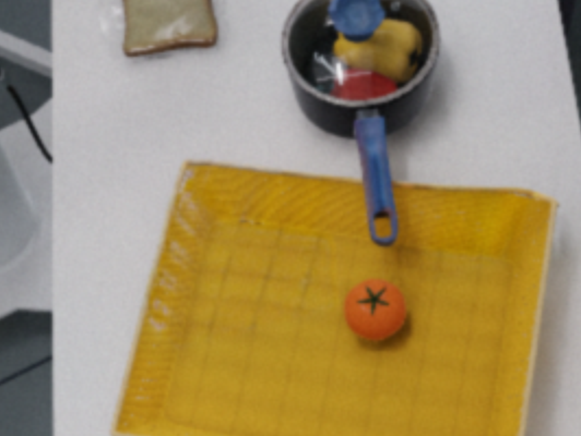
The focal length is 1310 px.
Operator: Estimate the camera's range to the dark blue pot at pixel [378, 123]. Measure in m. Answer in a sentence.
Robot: The range from the camera to the dark blue pot at pixel [378, 123] is 1.4 m.
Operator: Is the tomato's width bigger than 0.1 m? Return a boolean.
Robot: false
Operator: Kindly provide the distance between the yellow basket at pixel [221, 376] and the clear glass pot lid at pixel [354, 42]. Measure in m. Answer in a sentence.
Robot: Going straight from the yellow basket at pixel [221, 376] to the clear glass pot lid at pixel [354, 42] covers 0.4 m.
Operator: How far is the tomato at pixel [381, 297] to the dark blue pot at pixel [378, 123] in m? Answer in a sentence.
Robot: Taking depth into account, the tomato at pixel [381, 297] and the dark blue pot at pixel [378, 123] are 0.2 m apart.
